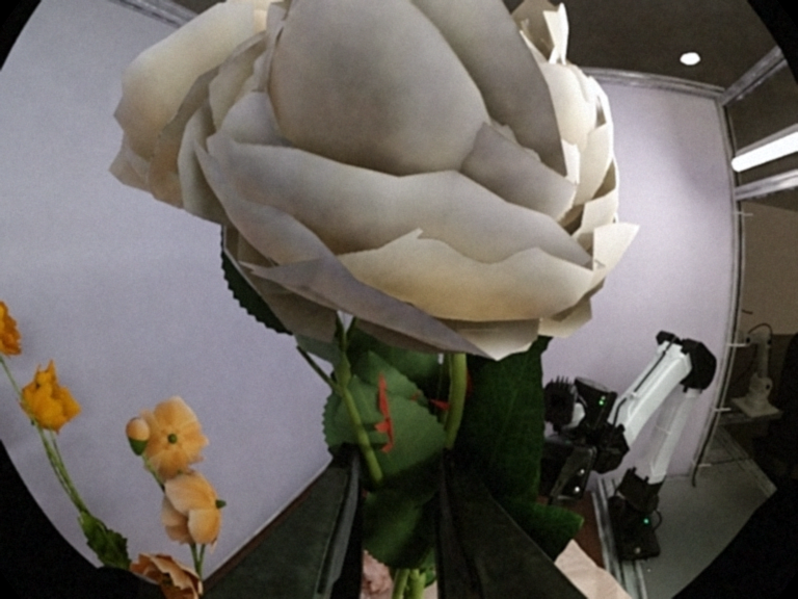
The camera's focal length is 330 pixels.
Question: The orange poppy spray at (40, 405) — how far ahead of the fingertips along the approach axis (centimetres)? Leave out the unit.
Answer: 1.3

Question: Can you see if the orange poppy spray at (40, 405) is left of the fingertips?
Answer: Yes

Question: How far up or down in the gripper frame must the TCP shift to be aligned with the orange poppy spray at (40, 405) (centimetres)?
Answer: down by 5.6

